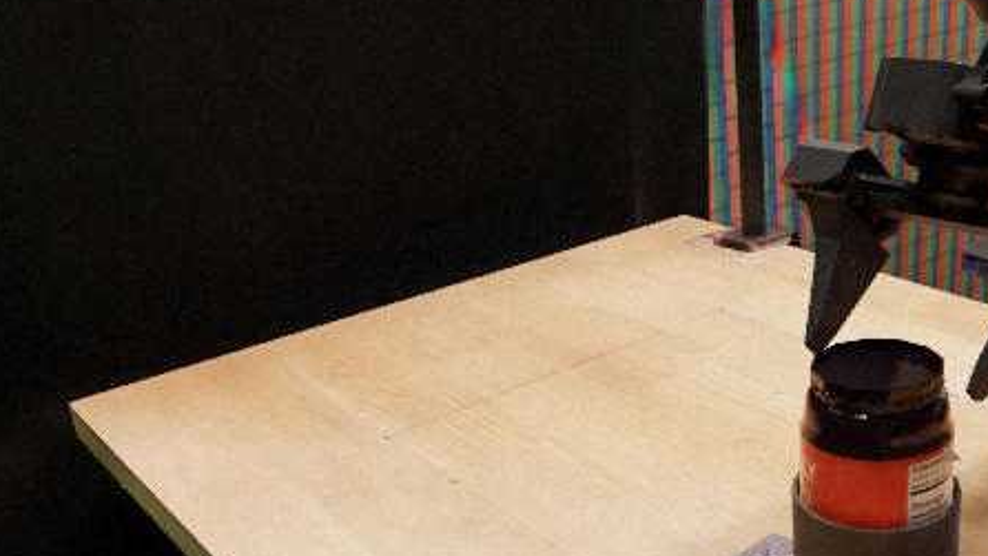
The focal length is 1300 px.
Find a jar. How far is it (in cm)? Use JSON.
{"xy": [891, 464], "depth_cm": 57.2}
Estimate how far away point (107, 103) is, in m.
0.950
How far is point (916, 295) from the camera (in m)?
1.017
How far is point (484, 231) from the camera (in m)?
1.169
